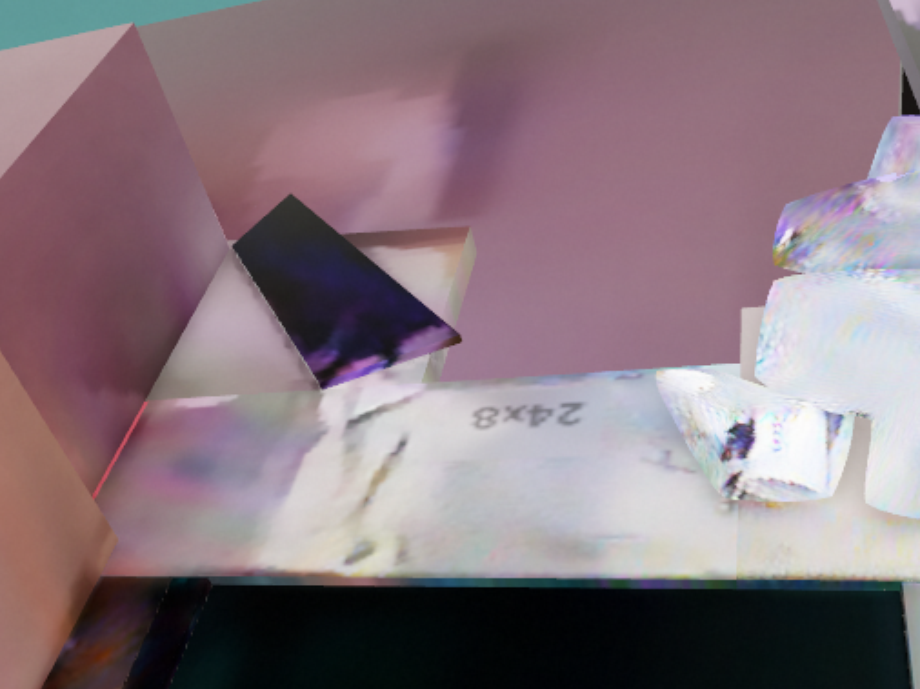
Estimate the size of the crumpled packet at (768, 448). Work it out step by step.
Real size ≈ 11.4 cm
Edges: (672, 418), (841, 472)
Apparent size = √((841 - 672)² + (472 - 418)²) = 177 px
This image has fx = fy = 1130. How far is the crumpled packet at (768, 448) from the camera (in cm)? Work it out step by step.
Distance = focal length × real size / apparent size = 1130 × 11.4 / 177 = 72.8 cm
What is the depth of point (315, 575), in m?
0.772
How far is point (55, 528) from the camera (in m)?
0.789
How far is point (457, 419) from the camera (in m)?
0.848
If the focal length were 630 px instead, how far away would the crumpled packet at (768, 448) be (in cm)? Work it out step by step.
Distance = focal length × real size / apparent size = 630 × 11.4 / 177 = 40.6 cm
